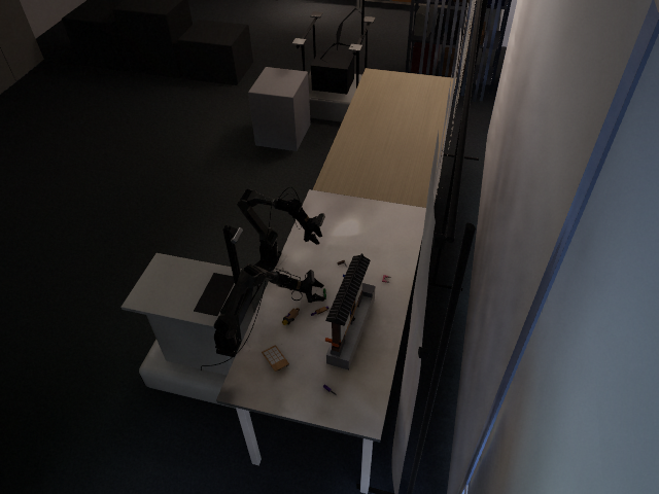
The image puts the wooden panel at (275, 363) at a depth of 2.55 metres.
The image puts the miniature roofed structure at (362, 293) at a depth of 2.75 metres.
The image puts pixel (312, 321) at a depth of 2.75 metres.
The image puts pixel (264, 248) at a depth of 2.92 metres.
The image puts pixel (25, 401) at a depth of 3.30 metres.
